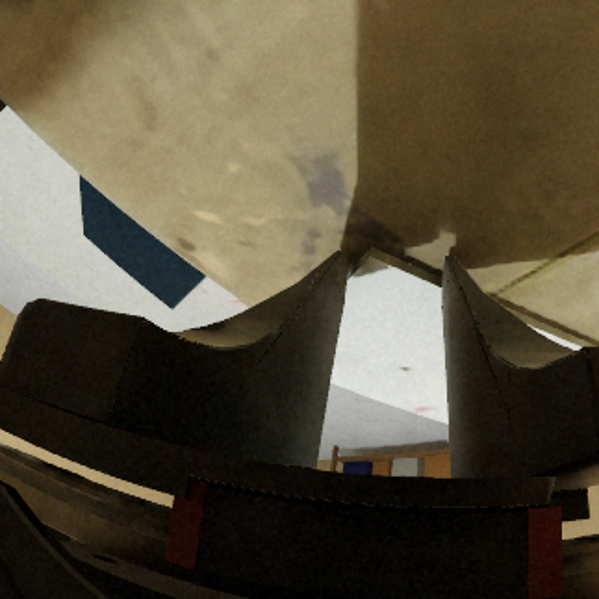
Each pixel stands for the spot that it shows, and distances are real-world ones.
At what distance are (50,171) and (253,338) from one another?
141.7 cm

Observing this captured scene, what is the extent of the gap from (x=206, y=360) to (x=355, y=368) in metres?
0.168

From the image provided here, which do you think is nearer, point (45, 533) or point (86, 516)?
point (45, 533)

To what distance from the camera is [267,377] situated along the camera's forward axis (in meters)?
0.083

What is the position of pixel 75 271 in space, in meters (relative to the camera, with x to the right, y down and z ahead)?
(-0.948, -0.078, 1.708)

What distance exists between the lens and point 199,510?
0.110ft

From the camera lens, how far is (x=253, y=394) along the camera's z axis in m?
0.076

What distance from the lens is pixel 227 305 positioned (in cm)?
159.4

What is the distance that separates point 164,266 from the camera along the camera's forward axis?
4.803 ft

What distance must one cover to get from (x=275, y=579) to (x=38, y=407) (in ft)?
0.090

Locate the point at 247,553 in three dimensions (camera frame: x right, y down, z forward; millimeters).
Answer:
(-5, 20, 32)

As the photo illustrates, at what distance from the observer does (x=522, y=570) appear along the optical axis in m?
0.027

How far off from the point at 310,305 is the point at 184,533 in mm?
78

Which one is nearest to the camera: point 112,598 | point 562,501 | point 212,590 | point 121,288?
point 112,598

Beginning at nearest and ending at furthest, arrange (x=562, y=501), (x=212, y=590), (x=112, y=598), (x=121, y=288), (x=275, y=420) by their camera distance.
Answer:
(x=112, y=598), (x=212, y=590), (x=562, y=501), (x=275, y=420), (x=121, y=288)

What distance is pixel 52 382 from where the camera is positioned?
4.2cm

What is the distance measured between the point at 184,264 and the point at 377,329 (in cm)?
131.0

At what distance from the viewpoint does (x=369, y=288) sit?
15.8 centimetres

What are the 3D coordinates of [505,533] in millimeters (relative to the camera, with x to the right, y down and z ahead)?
(14, 19, 28)

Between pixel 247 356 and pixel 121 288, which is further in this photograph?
pixel 121 288

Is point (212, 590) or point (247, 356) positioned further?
point (247, 356)

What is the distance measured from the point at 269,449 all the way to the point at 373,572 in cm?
5.8

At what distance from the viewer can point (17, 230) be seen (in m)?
1.576
